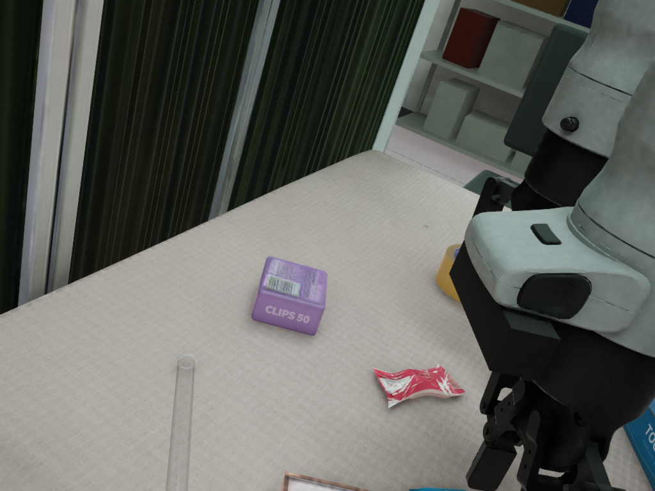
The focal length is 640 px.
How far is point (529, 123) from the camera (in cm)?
217.4
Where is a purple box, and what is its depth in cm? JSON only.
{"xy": [295, 293], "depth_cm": 62.5}
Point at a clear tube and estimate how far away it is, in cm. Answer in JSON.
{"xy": [176, 453], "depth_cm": 44.2}
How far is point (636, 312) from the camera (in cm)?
29.5
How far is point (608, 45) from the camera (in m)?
0.455
